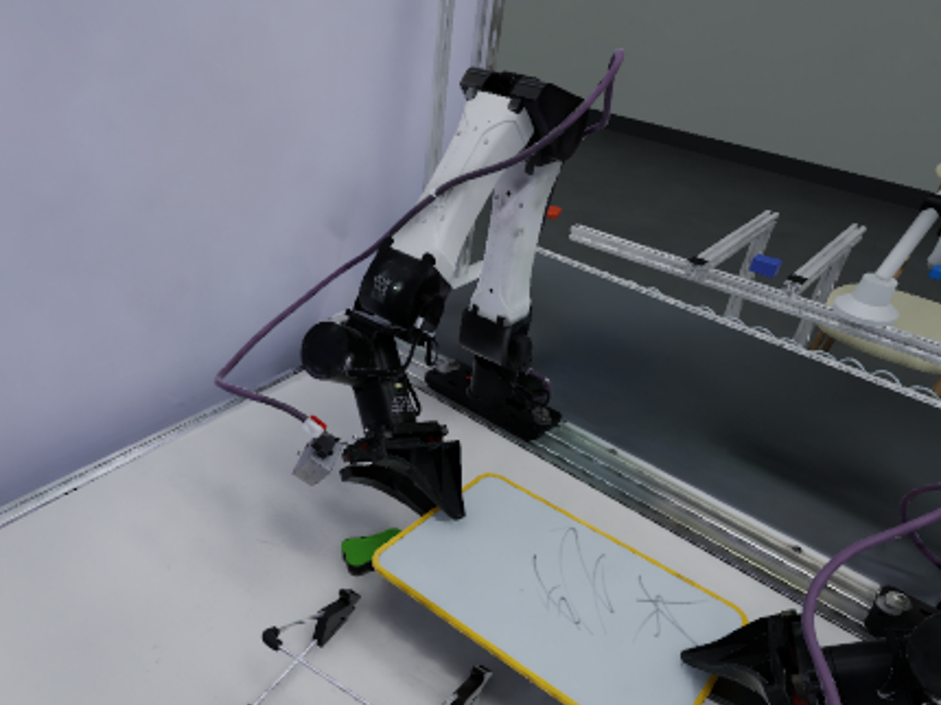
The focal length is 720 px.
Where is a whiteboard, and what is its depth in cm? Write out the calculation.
Pixel: (611, 601)
Opposite edges: (418, 519), (708, 693)
Size in pixels = √((708 - 418)² + (693 - 519)²) = 338 px
Physical size ≈ 30.1 cm
Distance from the camera = focal length × physical size / size in pixels = 720 × 30.1 / 338 = 64.1 cm
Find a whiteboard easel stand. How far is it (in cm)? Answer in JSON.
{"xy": [331, 620], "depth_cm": 69.8}
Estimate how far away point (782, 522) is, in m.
0.871
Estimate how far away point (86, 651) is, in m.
0.696
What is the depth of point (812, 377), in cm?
112.5
